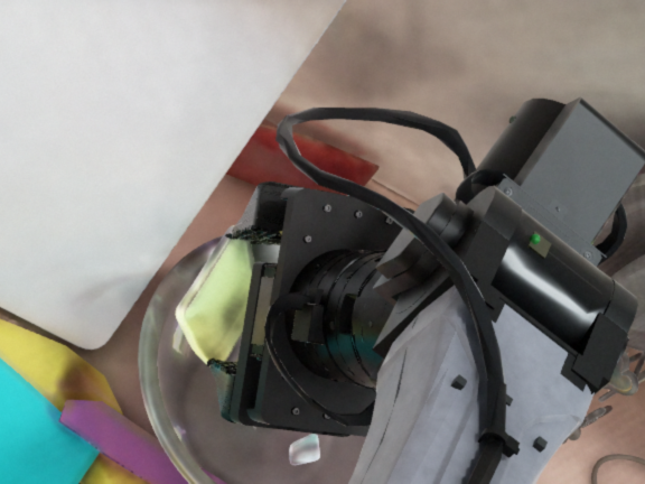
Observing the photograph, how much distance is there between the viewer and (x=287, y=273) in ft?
2.813

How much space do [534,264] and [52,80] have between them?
32.2 centimetres

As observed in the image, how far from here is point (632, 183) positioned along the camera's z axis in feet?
2.691

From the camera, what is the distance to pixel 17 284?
0.986 m

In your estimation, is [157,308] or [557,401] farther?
[157,308]

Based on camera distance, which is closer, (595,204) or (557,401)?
(557,401)

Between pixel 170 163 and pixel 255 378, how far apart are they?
0.466 feet

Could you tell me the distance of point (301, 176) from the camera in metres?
1.101

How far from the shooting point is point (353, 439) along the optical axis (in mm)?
1047

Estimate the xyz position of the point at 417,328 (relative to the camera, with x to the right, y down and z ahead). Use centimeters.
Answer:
(3.2, 3.0, 68.8)

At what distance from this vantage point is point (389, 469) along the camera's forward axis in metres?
0.627

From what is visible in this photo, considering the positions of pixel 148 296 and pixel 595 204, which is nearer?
pixel 595 204

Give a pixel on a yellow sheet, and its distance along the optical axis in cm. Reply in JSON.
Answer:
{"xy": [56, 380], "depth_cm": 99.1}

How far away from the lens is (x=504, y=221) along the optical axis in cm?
70.7

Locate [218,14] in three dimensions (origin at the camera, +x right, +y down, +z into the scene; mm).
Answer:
(-48, -106, 934)

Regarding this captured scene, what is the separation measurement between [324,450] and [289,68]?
213 mm

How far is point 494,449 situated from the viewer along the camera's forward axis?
0.634m

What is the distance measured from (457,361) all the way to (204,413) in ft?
1.241
